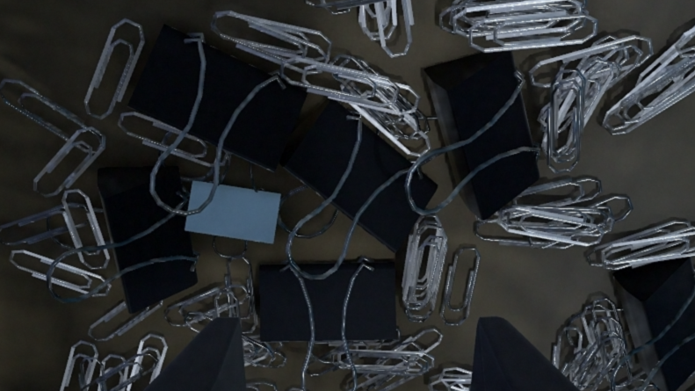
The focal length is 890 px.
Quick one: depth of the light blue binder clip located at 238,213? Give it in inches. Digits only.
7.8

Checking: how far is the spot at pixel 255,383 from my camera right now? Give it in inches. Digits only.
9.2

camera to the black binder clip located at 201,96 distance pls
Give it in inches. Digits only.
7.0

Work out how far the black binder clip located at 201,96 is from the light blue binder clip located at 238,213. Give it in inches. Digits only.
1.2

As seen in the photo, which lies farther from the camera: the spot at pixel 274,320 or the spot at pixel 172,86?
spot at pixel 274,320

